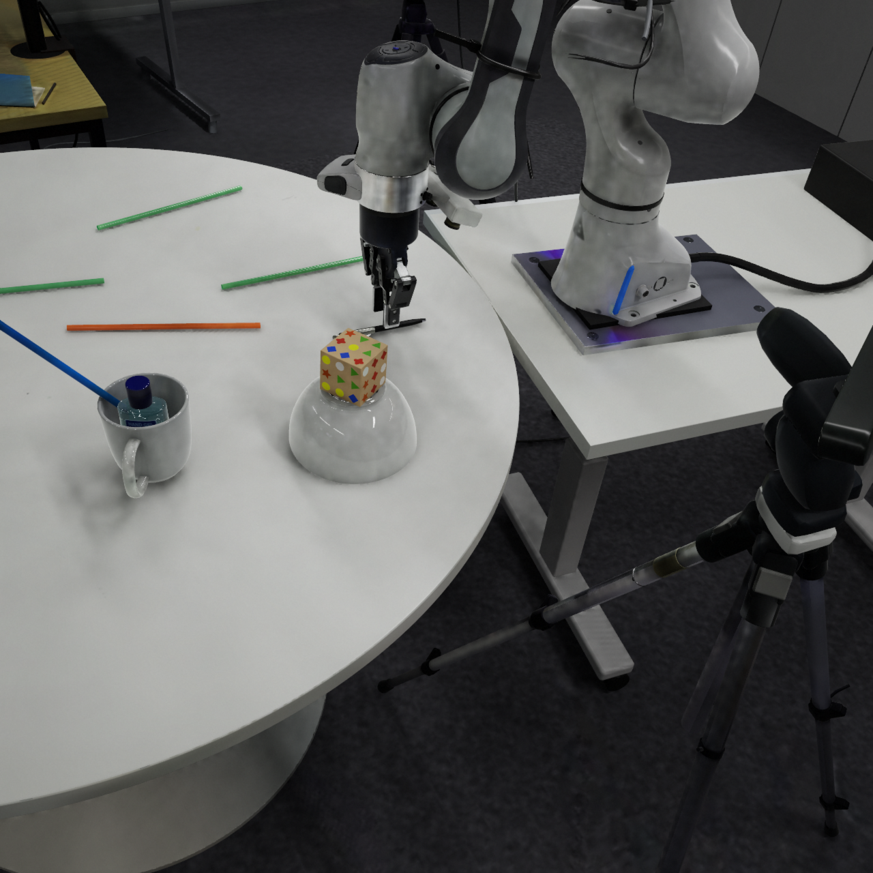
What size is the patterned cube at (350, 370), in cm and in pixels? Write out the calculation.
Physical span ≈ 7.5 cm
Edge pixels: (339, 397), (366, 335)
Apparent span = √((366 - 339)² + (397 - 335)²) = 68 px
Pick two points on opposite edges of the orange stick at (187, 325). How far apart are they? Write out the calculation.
Physical span ≈ 25.0 cm
Edge pixels: (66, 327), (260, 325)
Apparent span = √((260 - 66)² + (327 - 325)²) = 194 px
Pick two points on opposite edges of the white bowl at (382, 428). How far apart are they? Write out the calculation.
Physical span ≈ 14.6 cm
Edge pixels: (289, 428), (416, 432)
Apparent span = √((416 - 289)² + (432 - 428)²) = 127 px
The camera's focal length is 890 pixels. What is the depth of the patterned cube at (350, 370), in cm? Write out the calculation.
Depth = focal length · physical span / apparent span = 890 · 7.5 / 68 = 98.2 cm
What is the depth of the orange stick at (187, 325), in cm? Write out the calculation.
Depth = focal length · physical span / apparent span = 890 · 25.0 / 194 = 114.7 cm
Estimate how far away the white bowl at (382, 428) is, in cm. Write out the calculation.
Depth = focal length · physical span / apparent span = 890 · 14.6 / 127 = 102.3 cm
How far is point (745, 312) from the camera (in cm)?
131.2
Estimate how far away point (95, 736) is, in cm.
76.2
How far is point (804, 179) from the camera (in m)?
1.701
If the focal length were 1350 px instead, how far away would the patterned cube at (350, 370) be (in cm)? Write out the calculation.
Depth = focal length · physical span / apparent span = 1350 · 7.5 / 68 = 148.9 cm
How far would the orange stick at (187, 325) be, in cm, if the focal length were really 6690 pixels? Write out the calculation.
Depth = focal length · physical span / apparent span = 6690 · 25.0 / 194 = 862.1 cm
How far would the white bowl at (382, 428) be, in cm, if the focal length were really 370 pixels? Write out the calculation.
Depth = focal length · physical span / apparent span = 370 · 14.6 / 127 = 42.5 cm
